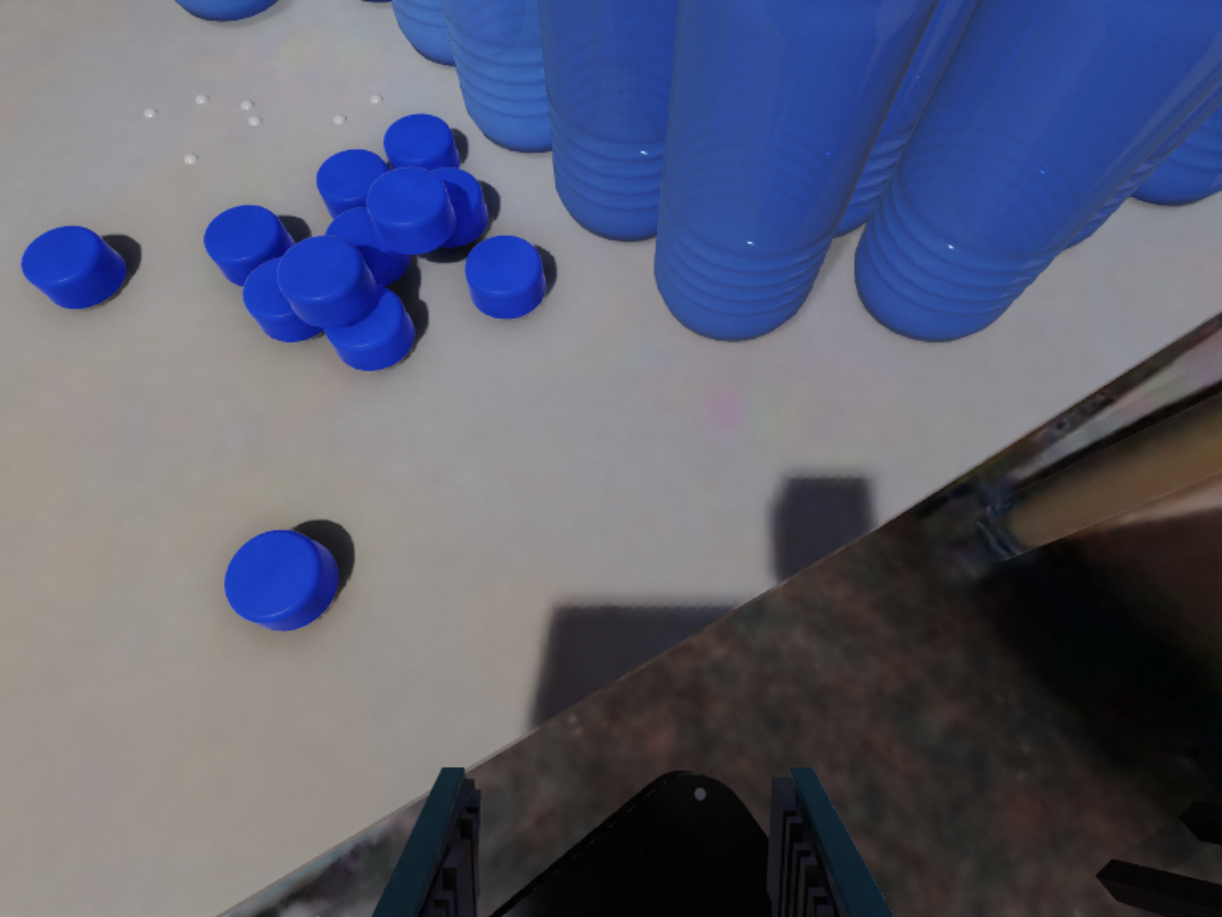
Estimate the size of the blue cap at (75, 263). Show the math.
Physical size ≈ 2.8 cm
Opposite edges: (47, 295), (100, 237)
Size in the image = √((100 − 47)² + (295 − 237)²) = 79 px
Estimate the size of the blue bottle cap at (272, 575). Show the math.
Physical size ≈ 3.0 cm
Opposite edges: (234, 556), (329, 604)
Size in the image = √((329 − 234)² + (604 − 556)²) = 106 px
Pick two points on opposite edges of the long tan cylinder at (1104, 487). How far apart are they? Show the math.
Physical size ≈ 8.7 cm
Opposite edges: (1089, 457), (1117, 514)
Size in the image = √((1117 − 1089)² + (514 − 457)²) = 64 px
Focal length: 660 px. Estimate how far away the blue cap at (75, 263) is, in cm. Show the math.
Distance = focal length × physical size ÷ size in the image = 660 × 2.8 ÷ 79 = 23.4 cm
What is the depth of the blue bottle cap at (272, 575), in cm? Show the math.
Distance = focal length × physical size ÷ size in the image = 660 × 3.0 ÷ 106 = 18.7 cm
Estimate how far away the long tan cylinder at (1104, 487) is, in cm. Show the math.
Distance = focal length × physical size ÷ size in the image = 660 × 8.7 ÷ 64 = 89.7 cm
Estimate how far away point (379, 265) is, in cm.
24.1
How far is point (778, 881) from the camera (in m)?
0.109
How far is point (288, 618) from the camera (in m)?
0.191
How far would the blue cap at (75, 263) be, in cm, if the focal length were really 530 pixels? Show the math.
Distance = focal length × physical size ÷ size in the image = 530 × 2.8 ÷ 79 = 18.8 cm
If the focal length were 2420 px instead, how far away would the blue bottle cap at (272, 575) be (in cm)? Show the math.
Distance = focal length × physical size ÷ size in the image = 2420 × 3.0 ÷ 106 = 68.5 cm
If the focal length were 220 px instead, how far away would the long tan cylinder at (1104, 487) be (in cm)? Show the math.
Distance = focal length × physical size ÷ size in the image = 220 × 8.7 ÷ 64 = 29.9 cm
